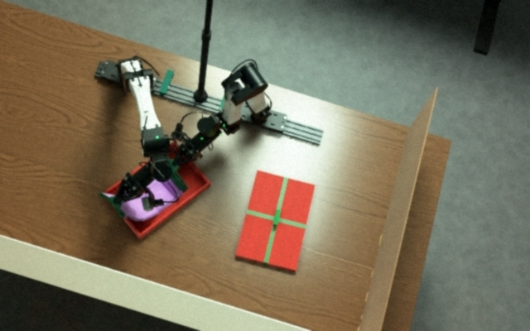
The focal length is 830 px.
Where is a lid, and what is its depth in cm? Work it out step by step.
Position in the image: (267, 229)
Endpoints: (265, 263), (287, 178)
Size in the image = √((287 - 265)² + (263 - 178)²) = 88 px
Real size ≈ 32.6 cm
Depth = focal length · real size / size in the image = 830 · 32.6 / 88 = 307.5 cm
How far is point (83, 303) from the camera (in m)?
3.490
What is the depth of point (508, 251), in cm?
378.0
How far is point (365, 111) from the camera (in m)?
3.955
